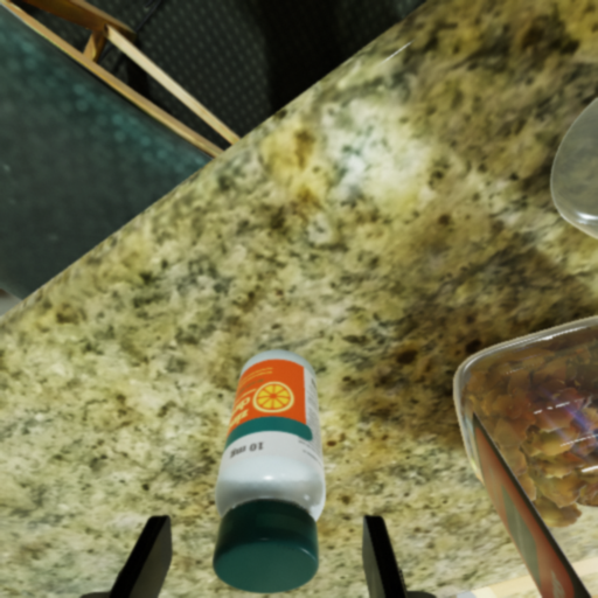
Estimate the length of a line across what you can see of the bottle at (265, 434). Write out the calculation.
Physical size ≈ 4.6 cm
Opposite edges: (228, 433), (321, 436)
Apparent size = √((321 - 228)² + (436 - 433)²) = 93 px
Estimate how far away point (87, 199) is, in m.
0.473
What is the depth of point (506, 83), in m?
0.140
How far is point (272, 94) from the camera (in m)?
0.962
